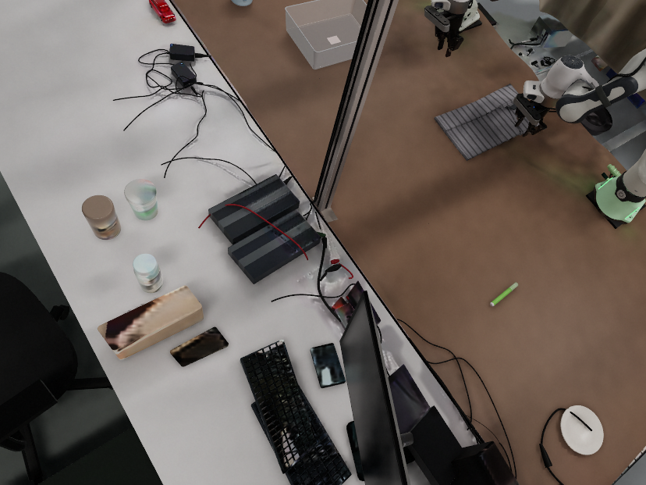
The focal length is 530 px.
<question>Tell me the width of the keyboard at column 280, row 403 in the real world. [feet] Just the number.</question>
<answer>0.4</answer>
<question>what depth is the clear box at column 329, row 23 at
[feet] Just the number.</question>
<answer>7.0</answer>
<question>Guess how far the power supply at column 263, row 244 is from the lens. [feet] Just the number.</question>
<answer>5.2</answer>
